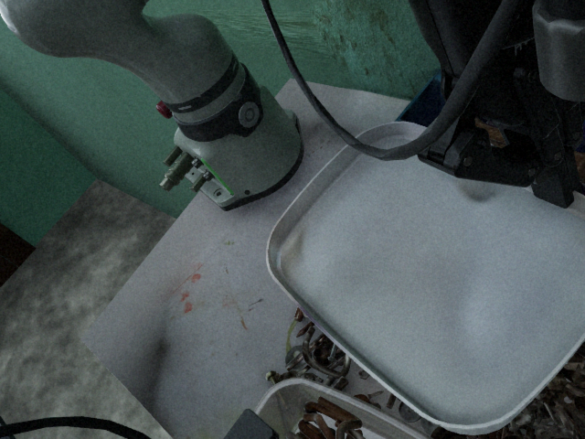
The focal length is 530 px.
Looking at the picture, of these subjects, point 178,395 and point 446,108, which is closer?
point 446,108

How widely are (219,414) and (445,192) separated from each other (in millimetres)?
402

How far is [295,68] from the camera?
1.241ft

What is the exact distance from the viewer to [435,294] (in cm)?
31.4

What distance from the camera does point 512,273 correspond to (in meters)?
0.299

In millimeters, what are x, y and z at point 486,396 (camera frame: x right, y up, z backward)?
(100, -91, -272)

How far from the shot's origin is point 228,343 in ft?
2.169

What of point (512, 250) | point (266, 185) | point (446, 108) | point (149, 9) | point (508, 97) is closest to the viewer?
point (446, 108)

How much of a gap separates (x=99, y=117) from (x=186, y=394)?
1.639m

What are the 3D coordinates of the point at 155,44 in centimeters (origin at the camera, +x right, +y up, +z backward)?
(-14.9, 19.1, -57.6)

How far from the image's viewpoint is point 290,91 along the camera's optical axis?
902 millimetres

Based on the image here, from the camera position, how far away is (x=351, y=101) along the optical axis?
818mm

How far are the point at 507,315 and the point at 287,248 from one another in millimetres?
159

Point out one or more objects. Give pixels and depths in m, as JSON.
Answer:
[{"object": "bent rusty bolt", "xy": [308, 416], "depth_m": 0.505}]

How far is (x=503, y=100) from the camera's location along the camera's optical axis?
23.4 centimetres

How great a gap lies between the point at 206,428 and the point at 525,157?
49.0cm

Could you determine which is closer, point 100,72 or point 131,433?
point 131,433

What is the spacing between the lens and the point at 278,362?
615 millimetres
